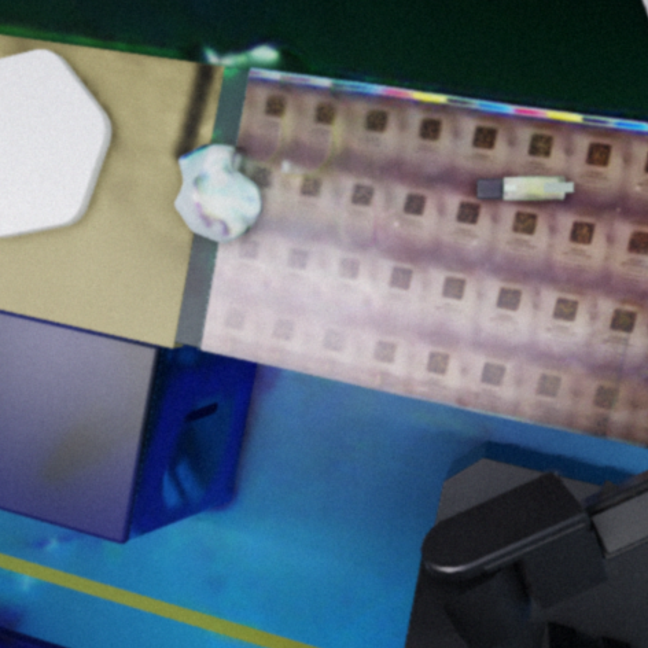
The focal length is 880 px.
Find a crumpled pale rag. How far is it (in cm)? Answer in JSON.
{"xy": [220, 209], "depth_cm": 111.0}
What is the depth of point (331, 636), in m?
1.951
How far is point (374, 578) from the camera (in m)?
1.925
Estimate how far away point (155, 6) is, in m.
1.183
